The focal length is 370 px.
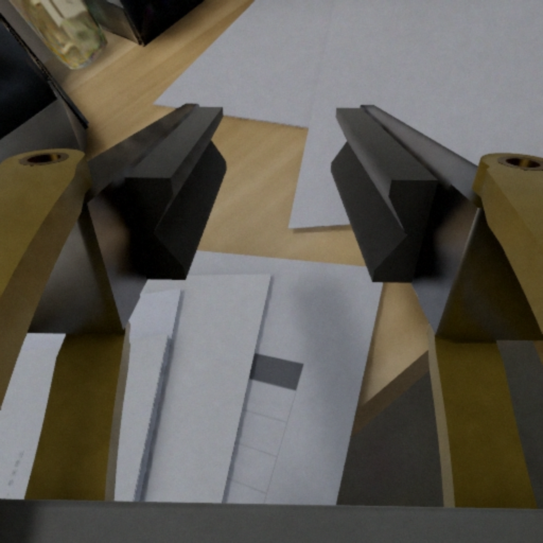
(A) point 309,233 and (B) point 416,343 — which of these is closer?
(B) point 416,343

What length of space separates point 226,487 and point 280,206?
131mm

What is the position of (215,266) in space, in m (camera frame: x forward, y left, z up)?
(0.186, 0.028, 0.002)

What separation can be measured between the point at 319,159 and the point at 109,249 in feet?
0.539

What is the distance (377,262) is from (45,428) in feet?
0.188

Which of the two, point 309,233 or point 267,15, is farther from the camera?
point 267,15

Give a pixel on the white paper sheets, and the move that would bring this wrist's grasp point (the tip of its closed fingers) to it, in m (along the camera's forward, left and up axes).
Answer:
(157,305), offset (0.058, 0.058, -0.060)

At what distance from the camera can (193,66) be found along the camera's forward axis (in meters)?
0.322

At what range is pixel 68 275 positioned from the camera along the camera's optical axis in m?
0.053

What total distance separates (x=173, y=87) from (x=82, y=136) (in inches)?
3.45

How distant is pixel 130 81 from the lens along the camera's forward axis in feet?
1.174

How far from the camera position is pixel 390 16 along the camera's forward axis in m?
0.253

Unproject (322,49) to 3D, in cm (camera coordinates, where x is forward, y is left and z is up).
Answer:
(26.4, -3.7, 15.9)

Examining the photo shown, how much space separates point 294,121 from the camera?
0.753 feet

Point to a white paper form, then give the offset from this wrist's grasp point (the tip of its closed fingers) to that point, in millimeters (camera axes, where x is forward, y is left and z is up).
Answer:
(272, 453), offset (8, 2, -107)

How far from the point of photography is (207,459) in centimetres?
13.4

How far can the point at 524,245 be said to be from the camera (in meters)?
0.032

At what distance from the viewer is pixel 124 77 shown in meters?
0.368

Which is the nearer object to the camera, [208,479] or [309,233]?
[208,479]
